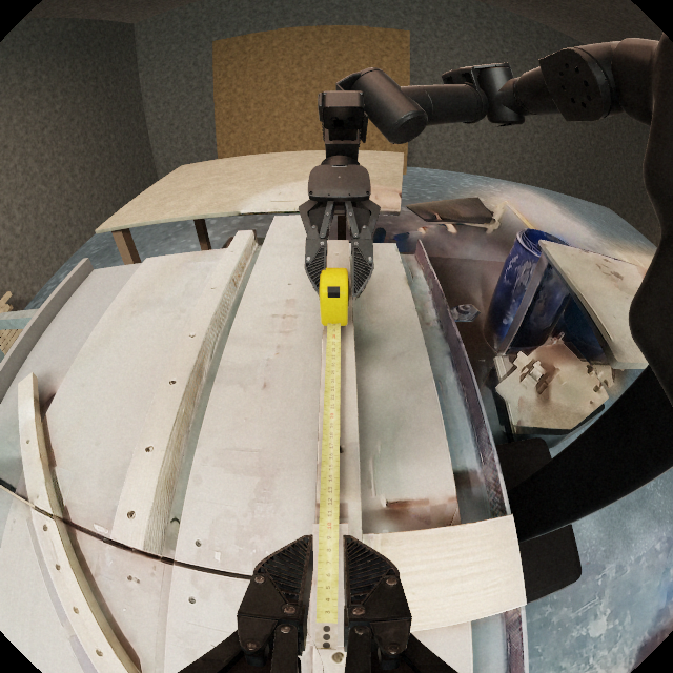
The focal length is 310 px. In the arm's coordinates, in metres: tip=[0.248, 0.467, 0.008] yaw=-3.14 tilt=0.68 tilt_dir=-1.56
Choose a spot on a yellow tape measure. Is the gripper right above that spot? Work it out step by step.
Yellow tape measure: at (327, 625)
Where the gripper would land: (330, 557)
Gap right in the picture ≈ -0.002 m
Gap up in the picture ≈ -0.054 m
Picture right, in the arm's axes = (cos(yaw), sin(yaw)) = (cos(-3.14), sin(-3.14)) = (-1.000, -0.002)
Picture up, in the arm's axes = (-sin(yaw), cos(yaw)) = (0.002, -1.000)
Move = gap right * picture right + gap up * picture up = -0.002 * (-1.000, -0.002) + (-0.054) * (0.002, -1.000) = (0.002, 0.054) m
Target = tip + move = (0.248, 0.467) + (0.002, 0.054) = (0.250, 0.521) m
Distance to move = sqrt(0.002^2 + 0.054^2) = 0.054 m
Lined up (within 0.02 m)? 0.054 >= 0.02, so no
